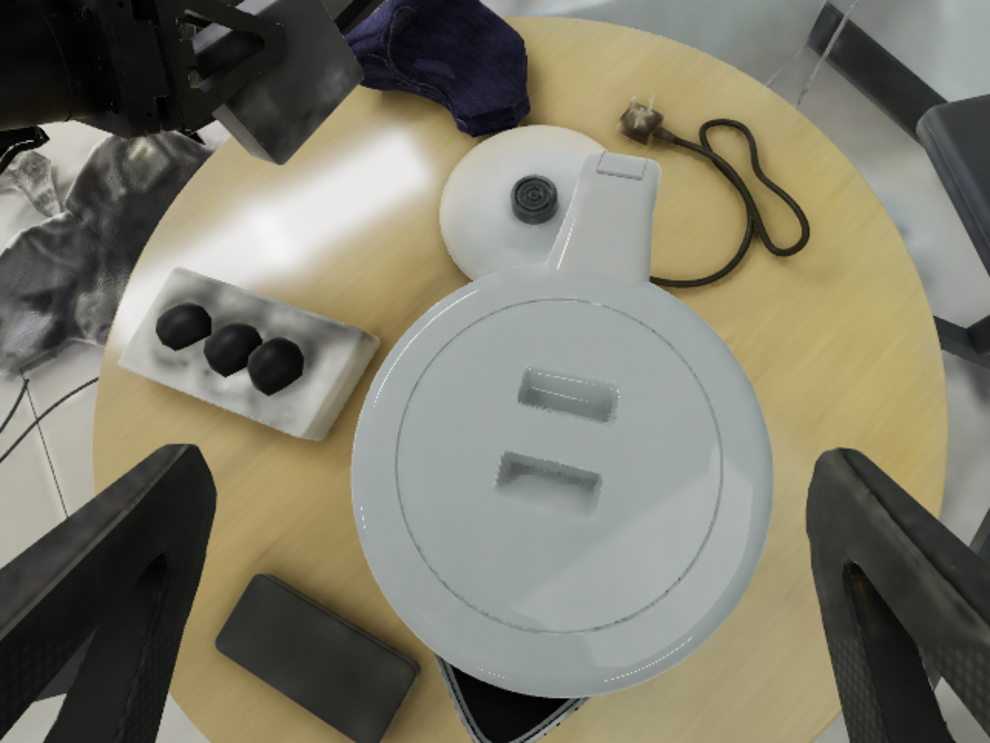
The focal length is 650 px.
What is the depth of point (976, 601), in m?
0.069
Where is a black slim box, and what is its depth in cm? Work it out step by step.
Position in the image: (309, 638)
Edge pixels: (232, 609), (399, 709)
Span in the image = √((399 − 232)² + (709 − 609)²) = 195 px
True span ≈ 11.8 cm
Depth = focal length × true span ÷ span in the image = 650 × 11.8 ÷ 195 = 39.3 cm
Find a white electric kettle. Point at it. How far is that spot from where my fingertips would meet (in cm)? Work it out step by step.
Where the fingertips would meet: at (511, 470), depth ≈ 10.1 cm
White electric kettle: at (639, 531), depth ≈ 19.0 cm
Ahead = object depth − fingertip depth = 19.0 − 10.1 = 8.9 cm
Right of the fingertips ≈ 3.6 cm
Down from the fingertips ≈ 4.3 cm
Straight-line distance = √(ahead² + right² + down²) = √(8.9² + 3.6² + 4.3²) = 10.5 cm
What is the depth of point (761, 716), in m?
0.371
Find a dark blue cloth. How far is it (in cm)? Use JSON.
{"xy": [444, 45], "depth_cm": 54.0}
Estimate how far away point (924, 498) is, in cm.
40.6
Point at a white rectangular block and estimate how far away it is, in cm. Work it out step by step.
Position in the image: (281, 383)
Edge pixels: (146, 311), (351, 392)
Span in the image = √((351 − 146)² + (392 − 311)²) = 220 px
True span ≈ 16.0 cm
Depth = focal length × true span ÷ span in the image = 650 × 16.0 ÷ 220 = 47.3 cm
